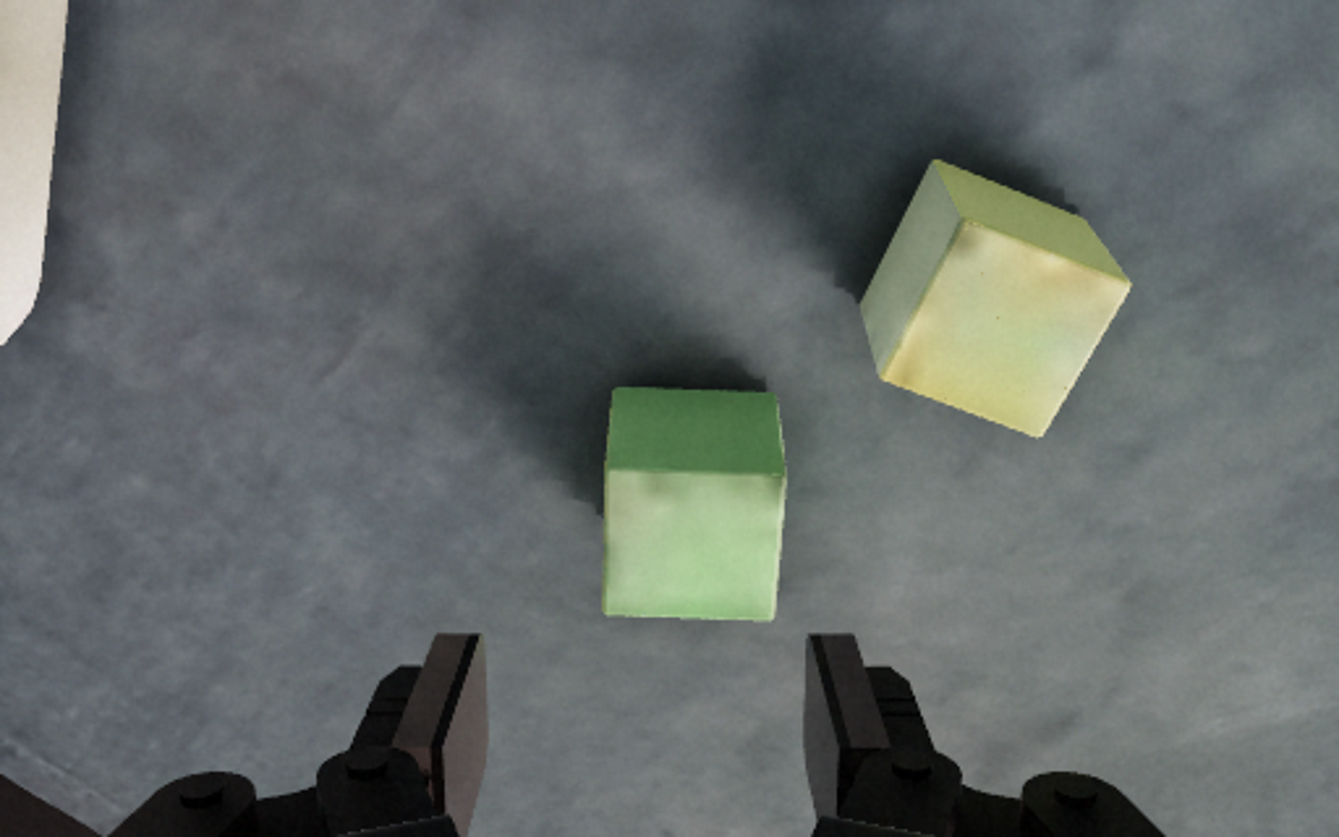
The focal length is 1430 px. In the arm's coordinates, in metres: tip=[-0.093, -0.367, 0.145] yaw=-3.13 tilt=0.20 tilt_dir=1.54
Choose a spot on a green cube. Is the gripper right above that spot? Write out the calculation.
Green cube: pixel (720, 506)
Spot straight below the gripper: (653, 474)
Offset right in the image ≈ 0.013 m
Offset up in the image ≈ -0.007 m
Image right, in the arm's axes = (cos(yaw), sin(yaw)) = (cos(-3.13), sin(-3.13)) = (-1.000, -0.012)
Image up, in the arm's axes = (-sin(yaw), cos(yaw)) = (0.012, -1.000)
Move = offset right × image right + offset up × image up = 0.013 × (-1.000, -0.012) + (-0.007) × (0.012, -1.000) = (-0.013, 0.007) m
Target = tip + move = (-0.093, -0.367) + (-0.013, 0.007) = (-0.106, -0.360) m
Distance to move = √((-0.013)² + 0.007²) = 0.015 m
Lined up (within 0.02 m)? 0.015 < 0.02, so yes
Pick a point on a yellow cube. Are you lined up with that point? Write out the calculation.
Yellow cube: pixel (961, 296)
Spot straight below the gripper: (653, 474)
Offset right in the image ≈ 0.055 m
Offset up in the image ≈ 0.036 m
Image right, in the arm's axes = (cos(yaw), sin(yaw)) = (cos(-3.13), sin(-3.13)) = (-1.000, -0.012)
Image up, in the arm's axes = (-sin(yaw), cos(yaw)) = (0.012, -1.000)
Move = offset right × image right + offset up × image up = 0.055 × (-1.000, -0.012) + 0.036 × (0.012, -1.000) = (-0.055, -0.037) m
Target = tip + move = (-0.093, -0.367) + (-0.055, -0.037) = (-0.148, -0.404) m
Distance to move = √((-0.055)² + (-0.037)²) = 0.066 m
Lined up (within 0.02 m)? 0.066 ≥ 0.02, so no
